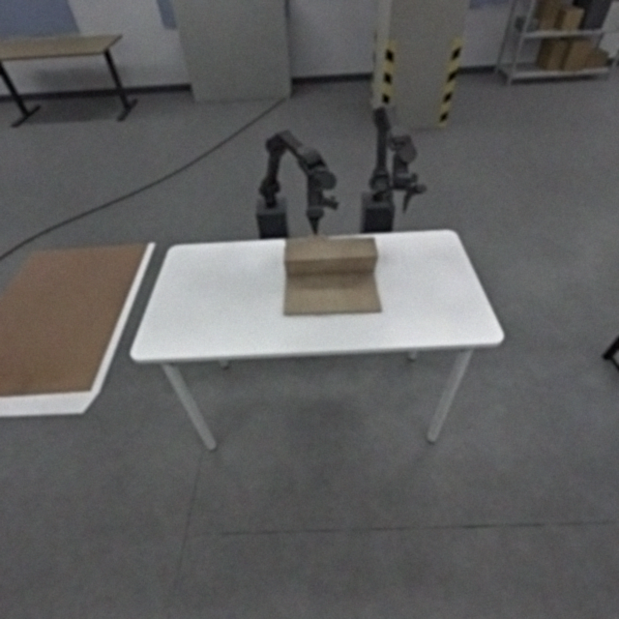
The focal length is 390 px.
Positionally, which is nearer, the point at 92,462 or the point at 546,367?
the point at 92,462

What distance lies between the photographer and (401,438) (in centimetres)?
185.2

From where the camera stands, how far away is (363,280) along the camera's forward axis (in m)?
1.430

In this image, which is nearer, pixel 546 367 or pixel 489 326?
pixel 489 326

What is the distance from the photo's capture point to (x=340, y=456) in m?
1.810

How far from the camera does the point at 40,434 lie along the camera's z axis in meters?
1.960

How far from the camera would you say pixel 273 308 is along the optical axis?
1371 mm

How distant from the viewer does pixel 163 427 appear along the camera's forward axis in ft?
6.402

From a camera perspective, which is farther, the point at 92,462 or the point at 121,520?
the point at 92,462

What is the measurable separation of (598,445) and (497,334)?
105.8 centimetres

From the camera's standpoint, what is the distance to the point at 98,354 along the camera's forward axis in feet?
7.499

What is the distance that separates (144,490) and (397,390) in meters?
1.292

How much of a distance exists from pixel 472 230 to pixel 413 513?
207.8 cm

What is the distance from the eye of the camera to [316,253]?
138.7cm

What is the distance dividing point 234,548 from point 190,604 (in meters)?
0.231

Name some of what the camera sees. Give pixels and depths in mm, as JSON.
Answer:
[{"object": "brown folded sheet", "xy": [349, 268], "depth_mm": 1431}]

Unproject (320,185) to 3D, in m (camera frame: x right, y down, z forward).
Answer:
(0.036, -0.407, 1.277)

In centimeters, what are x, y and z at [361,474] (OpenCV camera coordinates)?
(23.2, 73.9, 174.9)
